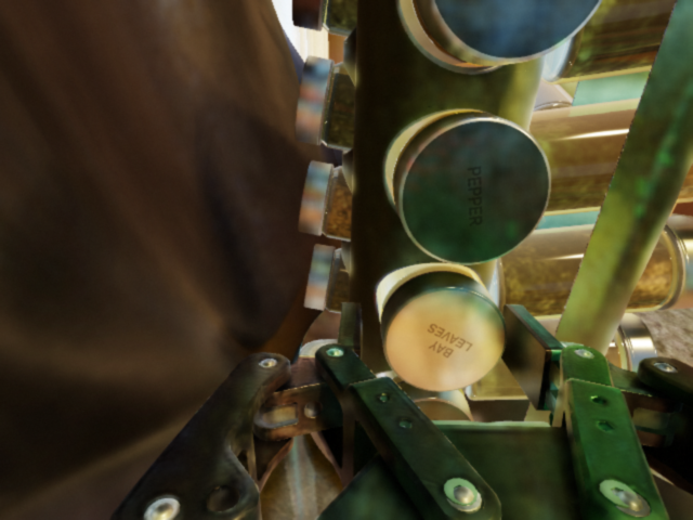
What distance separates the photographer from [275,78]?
0.390 m

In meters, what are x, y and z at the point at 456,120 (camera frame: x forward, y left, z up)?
(0.115, -0.030, 0.038)

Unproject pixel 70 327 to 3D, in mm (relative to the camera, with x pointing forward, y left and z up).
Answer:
(181, 118, -29)

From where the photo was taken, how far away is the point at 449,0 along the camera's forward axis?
0.096 metres

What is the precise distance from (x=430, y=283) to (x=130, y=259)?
0.557 ft

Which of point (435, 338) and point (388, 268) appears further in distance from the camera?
point (388, 268)

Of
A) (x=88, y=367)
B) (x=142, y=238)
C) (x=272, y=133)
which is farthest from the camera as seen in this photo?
(x=272, y=133)

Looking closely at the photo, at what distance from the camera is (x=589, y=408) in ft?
0.295

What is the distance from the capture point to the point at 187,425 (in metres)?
0.090

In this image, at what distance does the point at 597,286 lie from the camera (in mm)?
172

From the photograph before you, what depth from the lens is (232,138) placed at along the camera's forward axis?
29.5 cm

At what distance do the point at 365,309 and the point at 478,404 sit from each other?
11.2 centimetres

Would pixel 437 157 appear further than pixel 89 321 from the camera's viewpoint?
No

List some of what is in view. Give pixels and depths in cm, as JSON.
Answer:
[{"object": "spice jar", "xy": [456, 209], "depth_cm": 12.3}]

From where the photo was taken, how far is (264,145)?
359 mm

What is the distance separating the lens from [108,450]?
0.706 feet

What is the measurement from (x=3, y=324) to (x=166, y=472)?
12.7cm

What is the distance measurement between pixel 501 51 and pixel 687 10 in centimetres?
6.9
